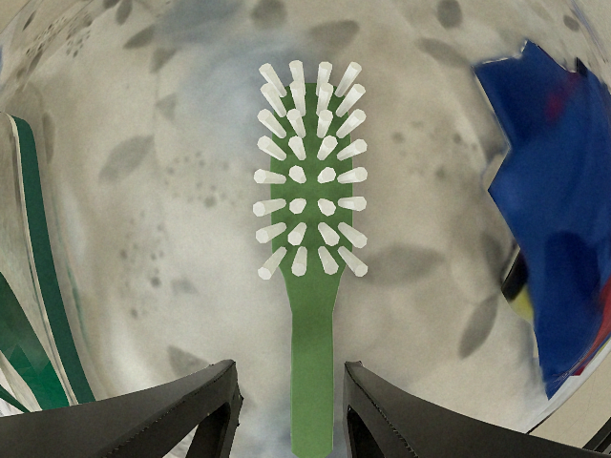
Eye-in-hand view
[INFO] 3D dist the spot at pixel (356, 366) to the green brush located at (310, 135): 7.0 cm
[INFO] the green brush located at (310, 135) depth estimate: 8.1 cm
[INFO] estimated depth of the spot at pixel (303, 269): 7.0 cm
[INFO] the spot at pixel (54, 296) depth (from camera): 8.5 cm
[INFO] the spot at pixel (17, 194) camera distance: 7.2 cm
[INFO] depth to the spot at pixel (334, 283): 8.2 cm
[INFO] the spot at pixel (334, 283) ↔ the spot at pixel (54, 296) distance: 12.7 cm
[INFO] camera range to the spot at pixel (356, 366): 6.7 cm
